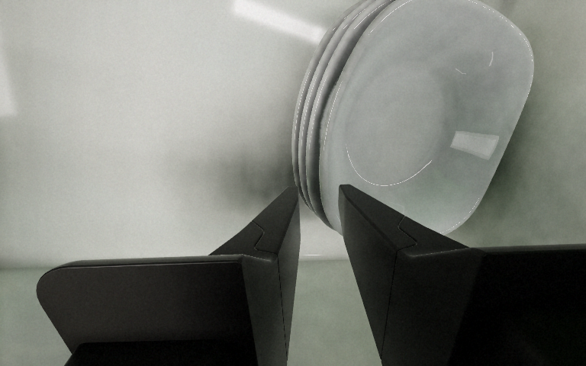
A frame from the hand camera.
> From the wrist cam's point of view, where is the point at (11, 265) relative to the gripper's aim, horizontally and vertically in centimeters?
Relative to where the gripper currently aims, the point at (11, 265) lies 15.1 cm to the left and 4.5 cm down.
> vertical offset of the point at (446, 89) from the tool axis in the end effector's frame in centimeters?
Relative to where the jaws point in the wrist view, the point at (446, 89) is 3.0 cm up.
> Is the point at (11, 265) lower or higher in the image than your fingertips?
In the image, the point at (11, 265) appears lower than the fingertips.
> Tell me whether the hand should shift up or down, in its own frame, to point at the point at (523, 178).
To aim directly at the point at (523, 178), the end effector must shift, in its own frame, down.
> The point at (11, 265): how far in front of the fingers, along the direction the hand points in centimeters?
In the pointing direction, the distance still to close between the jaws and the point at (11, 265) is 1.1 cm.
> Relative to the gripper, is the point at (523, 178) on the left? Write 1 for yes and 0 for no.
0
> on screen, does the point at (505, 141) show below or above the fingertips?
In the image, the point at (505, 141) is above the fingertips.
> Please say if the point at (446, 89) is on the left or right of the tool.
With respect to the fingers, the point at (446, 89) is located on the right.
